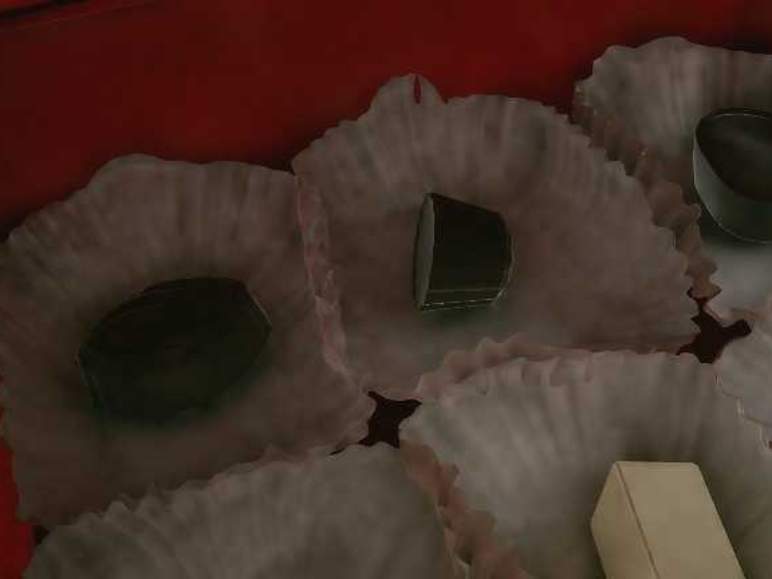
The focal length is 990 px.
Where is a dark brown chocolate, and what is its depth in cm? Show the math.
Position in the image: (162, 358)
Endpoints: (83, 376), (267, 315)
Size in the image = √((267 - 83)² + (376 - 315)²) = 194 px
Physical size ≈ 3.7 cm
Depth = focal length · physical size / size in the image = 990 · 3.7 / 194 = 18.9 cm
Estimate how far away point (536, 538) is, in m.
0.178
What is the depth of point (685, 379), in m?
0.180
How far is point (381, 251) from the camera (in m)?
0.228
